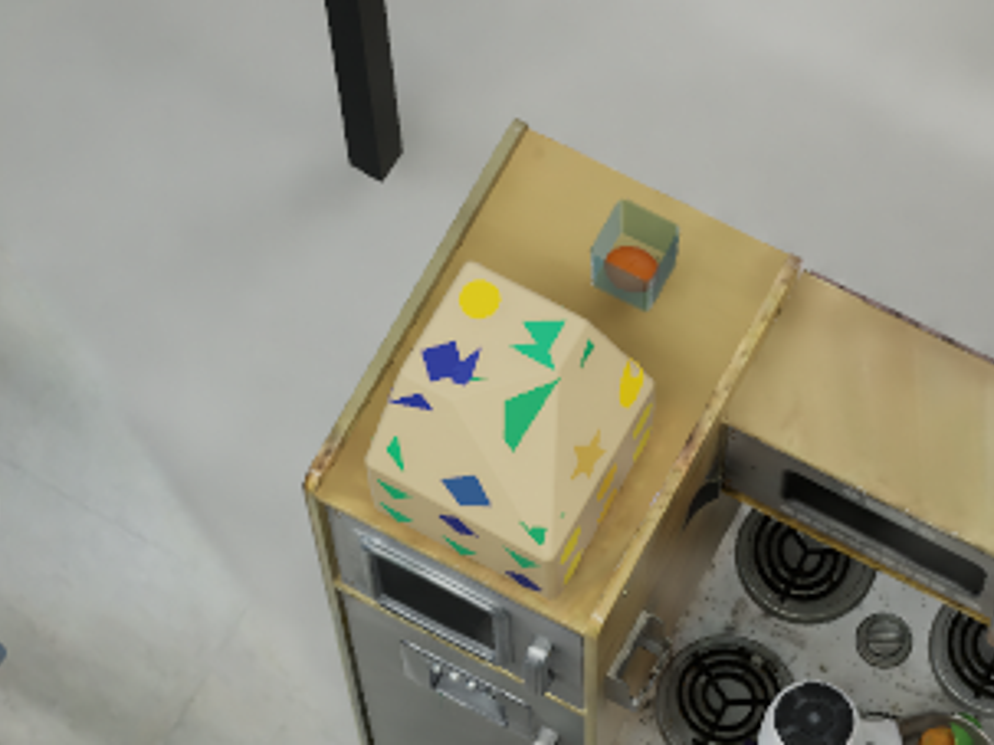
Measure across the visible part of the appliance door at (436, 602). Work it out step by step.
Actual size ≈ 25.0 cm
Edge pixels: (335, 550), (583, 679)
Apparent size = sqrt((583 - 335)^2 + (679 - 550)^2) = 280 px
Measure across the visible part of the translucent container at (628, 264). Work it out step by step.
Actual size ≈ 8.3 cm
Edge pixels: (613, 296), (655, 213)
Apparent size = sqrt((655 - 613)^2 + (296 - 213)^2) = 93 px
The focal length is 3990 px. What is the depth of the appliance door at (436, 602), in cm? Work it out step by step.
Distance from the camera = focal length * actual size / apparent size = 3990 * 25.0 / 280 = 356.2 cm
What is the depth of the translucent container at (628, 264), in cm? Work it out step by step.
Distance from the camera = focal length * actual size / apparent size = 3990 * 8.3 / 93 = 356.1 cm
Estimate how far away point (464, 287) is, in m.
3.258
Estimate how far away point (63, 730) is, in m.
4.344
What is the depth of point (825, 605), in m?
3.776
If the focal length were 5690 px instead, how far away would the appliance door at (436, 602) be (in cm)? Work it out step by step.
Distance from the camera = focal length * actual size / apparent size = 5690 * 25.0 / 280 = 508.0 cm
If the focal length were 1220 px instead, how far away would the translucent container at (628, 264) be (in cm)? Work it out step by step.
Distance from the camera = focal length * actual size / apparent size = 1220 * 8.3 / 93 = 108.9 cm
